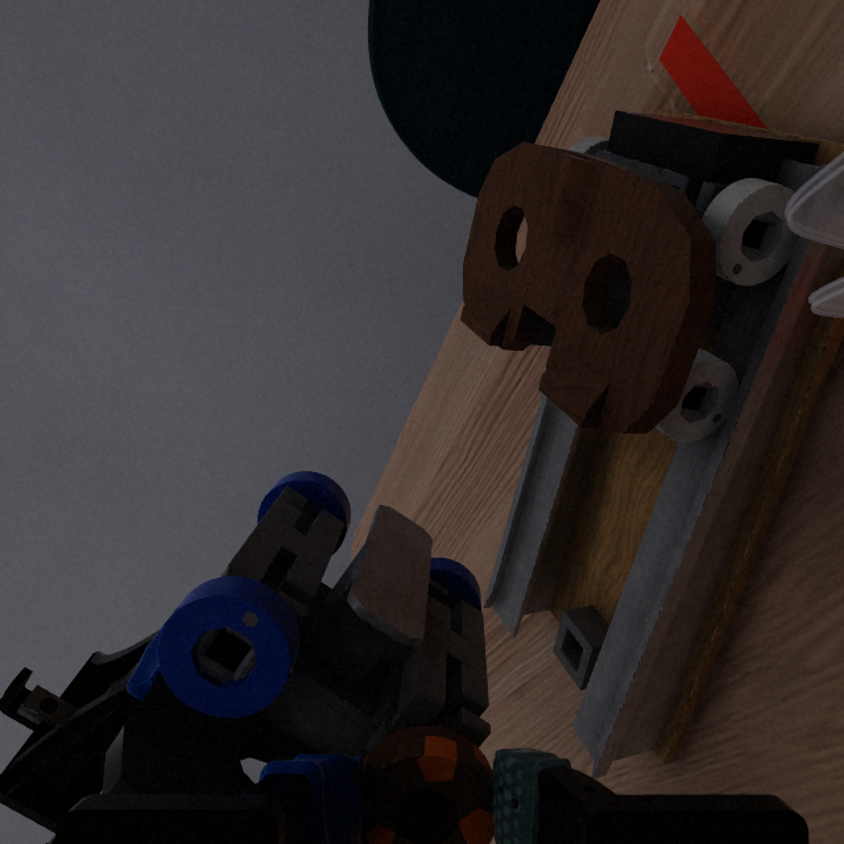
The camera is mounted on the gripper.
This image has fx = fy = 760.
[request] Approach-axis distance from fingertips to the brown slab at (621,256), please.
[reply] ~4.2 cm
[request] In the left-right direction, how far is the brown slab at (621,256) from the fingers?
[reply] 6.2 cm to the right
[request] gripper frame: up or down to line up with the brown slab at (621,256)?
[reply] up
